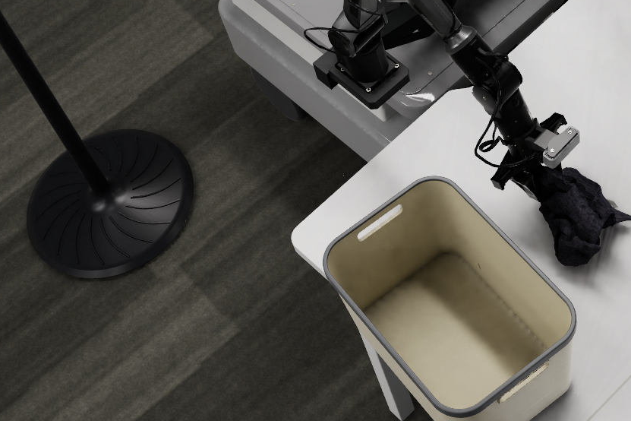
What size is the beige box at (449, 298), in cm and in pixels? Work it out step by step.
True size ≈ 39.4 cm
Opposite edges: (375, 208), (543, 410)
Size in the image = √((543 − 375)² + (410 − 208)²) = 263 px
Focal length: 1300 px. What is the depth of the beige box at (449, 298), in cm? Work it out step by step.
Depth = focal length × true size / size in the image = 1300 × 39.4 / 263 = 194.8 cm
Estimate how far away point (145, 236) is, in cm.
317.5
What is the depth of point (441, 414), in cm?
183.9
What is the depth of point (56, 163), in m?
3.359
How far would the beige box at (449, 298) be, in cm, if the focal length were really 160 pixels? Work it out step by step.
Depth = focal length × true size / size in the image = 160 × 39.4 / 263 = 24.0 cm
